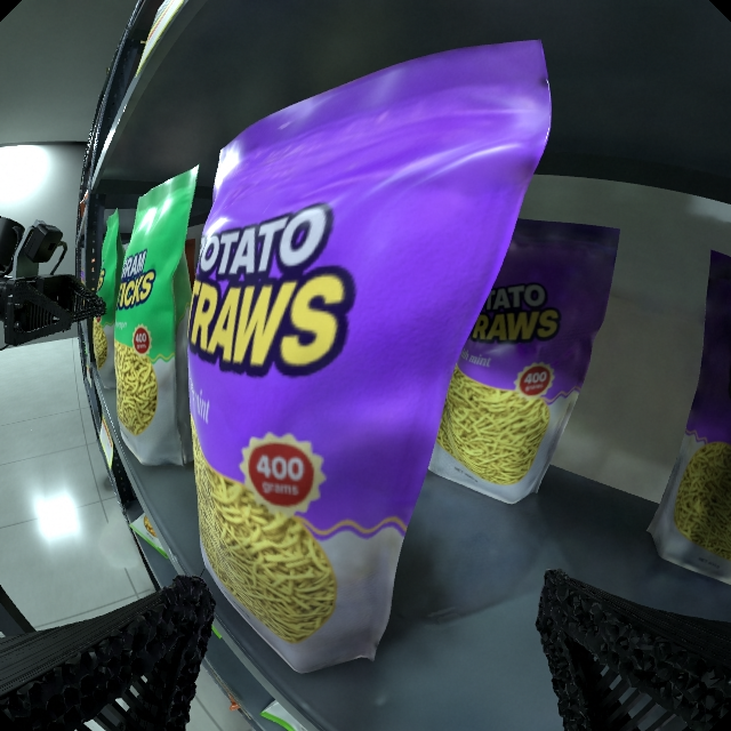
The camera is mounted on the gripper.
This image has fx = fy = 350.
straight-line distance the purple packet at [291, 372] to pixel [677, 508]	33.1 cm.
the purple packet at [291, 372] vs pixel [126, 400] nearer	The purple packet at [291, 372].
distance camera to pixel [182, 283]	26.4 cm.
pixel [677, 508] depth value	19.4 cm.
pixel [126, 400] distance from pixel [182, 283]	14.3 cm.
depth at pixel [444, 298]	9.4 cm.
